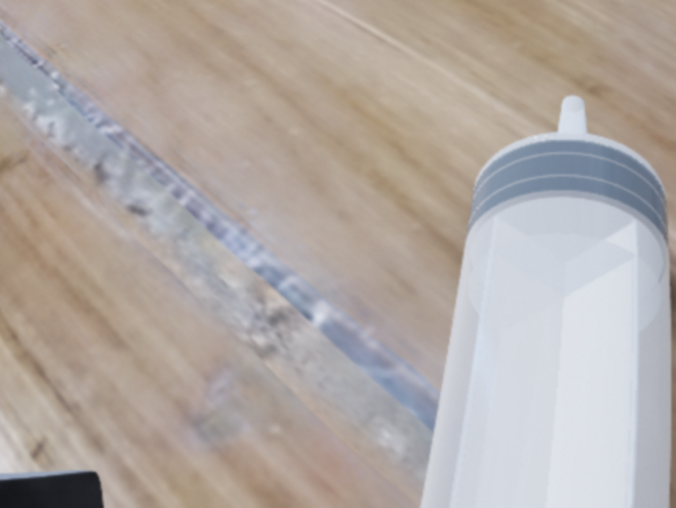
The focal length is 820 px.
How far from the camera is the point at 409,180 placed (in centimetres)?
23.0

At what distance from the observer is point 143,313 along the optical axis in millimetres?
214

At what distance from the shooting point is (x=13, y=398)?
0.204 meters

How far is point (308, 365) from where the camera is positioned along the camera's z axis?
0.200m

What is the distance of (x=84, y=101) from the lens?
26.7cm

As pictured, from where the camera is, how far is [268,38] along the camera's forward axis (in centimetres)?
27.4

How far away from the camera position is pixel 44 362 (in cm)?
20.9

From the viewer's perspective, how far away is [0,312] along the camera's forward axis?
220 mm

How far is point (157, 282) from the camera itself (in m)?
0.220

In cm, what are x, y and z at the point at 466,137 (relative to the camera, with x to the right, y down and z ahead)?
(3.8, -3.4, 23.7)

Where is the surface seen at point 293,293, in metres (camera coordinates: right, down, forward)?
(-0.012, 0.010, 0.213)
